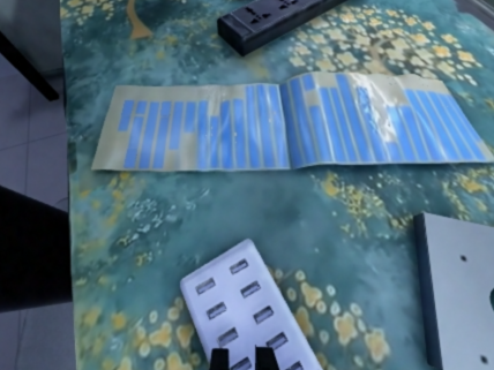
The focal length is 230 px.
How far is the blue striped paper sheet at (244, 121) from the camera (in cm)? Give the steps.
True size ≈ 36.4 cm
Edge pixels: (102, 127), (463, 114)
Size in the image = √((463 - 102)² + (127 - 114)²) = 361 px
Distance from the camera = focal length · true size / size in the image = 230 · 36.4 / 361 = 23.2 cm
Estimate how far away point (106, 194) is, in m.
0.209
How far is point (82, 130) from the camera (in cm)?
24.0
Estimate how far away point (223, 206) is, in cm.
20.3
